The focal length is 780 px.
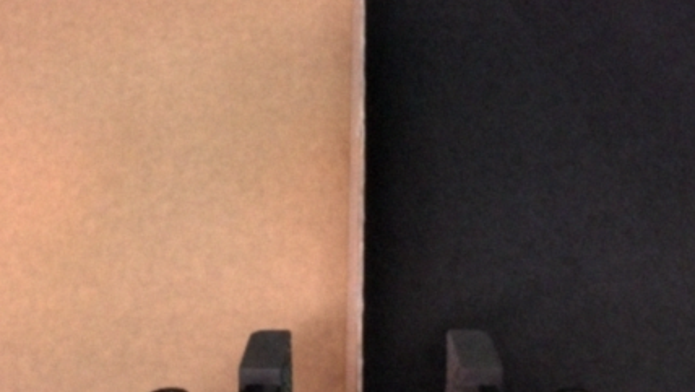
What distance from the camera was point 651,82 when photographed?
231 mm

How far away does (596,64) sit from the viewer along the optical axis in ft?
0.766

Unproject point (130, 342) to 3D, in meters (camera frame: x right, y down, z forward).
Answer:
(-0.056, 0.038, 0.201)

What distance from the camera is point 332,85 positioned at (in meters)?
0.230

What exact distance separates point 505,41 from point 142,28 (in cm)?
11.1

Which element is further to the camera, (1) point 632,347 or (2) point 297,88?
(2) point 297,88

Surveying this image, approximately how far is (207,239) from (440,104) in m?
0.078

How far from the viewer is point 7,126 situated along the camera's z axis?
22.6 cm

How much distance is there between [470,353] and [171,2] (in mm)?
154

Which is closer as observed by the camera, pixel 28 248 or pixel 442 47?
pixel 28 248

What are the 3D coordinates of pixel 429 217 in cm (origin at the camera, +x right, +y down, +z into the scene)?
(2.3, 0.6, 21.5)

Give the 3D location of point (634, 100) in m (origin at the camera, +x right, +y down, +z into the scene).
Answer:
(0.084, -0.028, 0.229)

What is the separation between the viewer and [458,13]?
0.241 m

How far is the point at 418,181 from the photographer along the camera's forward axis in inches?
8.63

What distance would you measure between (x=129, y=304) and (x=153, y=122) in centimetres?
5.4

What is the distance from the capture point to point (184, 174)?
22.0 cm

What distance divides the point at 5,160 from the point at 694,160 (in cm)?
19.6

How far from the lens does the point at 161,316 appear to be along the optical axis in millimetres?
204

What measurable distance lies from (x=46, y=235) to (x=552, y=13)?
16.2cm

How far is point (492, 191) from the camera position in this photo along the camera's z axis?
8.58 inches
